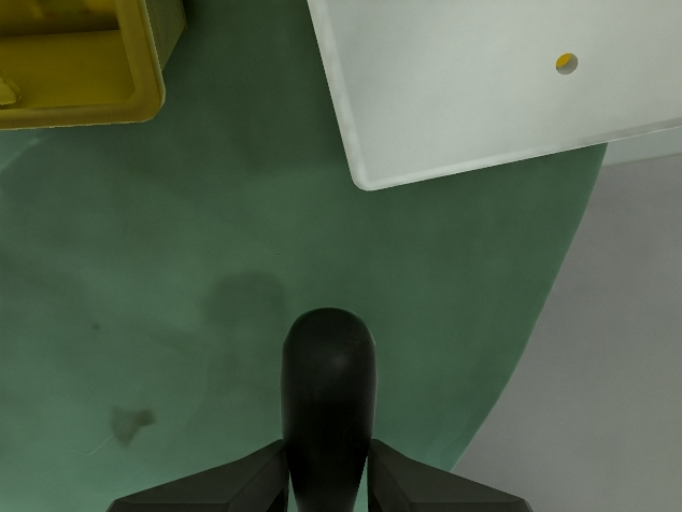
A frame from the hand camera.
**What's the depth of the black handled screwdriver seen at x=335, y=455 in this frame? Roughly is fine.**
15 cm.

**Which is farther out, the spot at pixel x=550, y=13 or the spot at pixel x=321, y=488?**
The spot at pixel x=321, y=488.

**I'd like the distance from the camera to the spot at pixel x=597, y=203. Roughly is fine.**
95 cm.

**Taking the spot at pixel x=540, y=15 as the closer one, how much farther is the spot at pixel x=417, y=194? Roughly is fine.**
8 cm.

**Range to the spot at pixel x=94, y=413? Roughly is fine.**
23 cm.

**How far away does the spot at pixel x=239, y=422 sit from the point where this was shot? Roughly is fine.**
23 cm.

